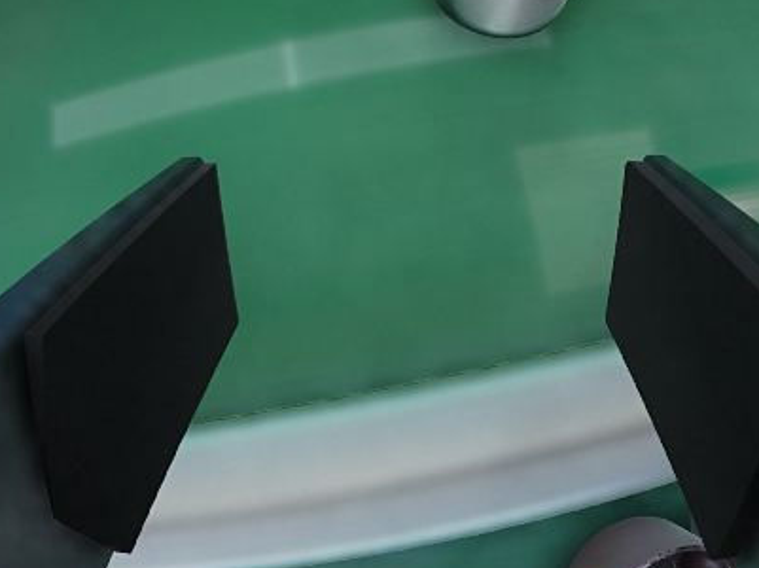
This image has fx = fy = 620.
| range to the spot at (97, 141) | 17.1 centimeters. |
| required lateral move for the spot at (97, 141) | Left. |
